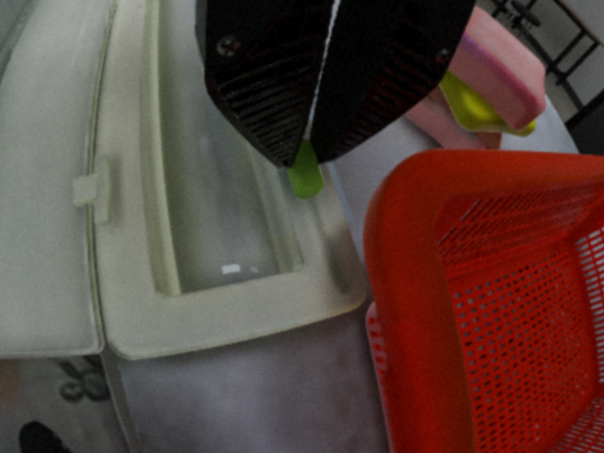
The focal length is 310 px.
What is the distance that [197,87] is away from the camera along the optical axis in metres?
0.13

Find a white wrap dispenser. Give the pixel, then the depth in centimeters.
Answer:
(30, 131), 9.2 centimeters

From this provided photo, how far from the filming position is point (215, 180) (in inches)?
4.50

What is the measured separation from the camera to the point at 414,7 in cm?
5.7

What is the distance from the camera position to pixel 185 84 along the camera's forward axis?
0.13 m

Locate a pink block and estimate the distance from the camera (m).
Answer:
[501,83], 0.163 m

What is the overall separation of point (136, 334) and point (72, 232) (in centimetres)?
4.4

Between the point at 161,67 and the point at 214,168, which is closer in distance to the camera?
the point at 214,168

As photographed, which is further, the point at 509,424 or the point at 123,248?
the point at 509,424

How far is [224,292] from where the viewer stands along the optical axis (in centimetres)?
9.2

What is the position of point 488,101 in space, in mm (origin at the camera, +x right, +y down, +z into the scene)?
(137, -87, 181)

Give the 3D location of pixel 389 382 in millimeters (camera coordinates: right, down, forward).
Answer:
(23, 41, 70)

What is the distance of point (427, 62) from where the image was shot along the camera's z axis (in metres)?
0.07

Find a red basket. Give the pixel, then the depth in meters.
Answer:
(423, 437), 0.060 meters

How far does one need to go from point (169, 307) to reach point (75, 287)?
35 mm

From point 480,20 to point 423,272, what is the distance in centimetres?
23.0

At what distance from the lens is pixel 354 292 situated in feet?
0.33

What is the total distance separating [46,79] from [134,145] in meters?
0.08

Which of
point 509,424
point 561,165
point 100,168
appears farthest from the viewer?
point 509,424

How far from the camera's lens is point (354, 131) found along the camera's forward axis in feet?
0.31
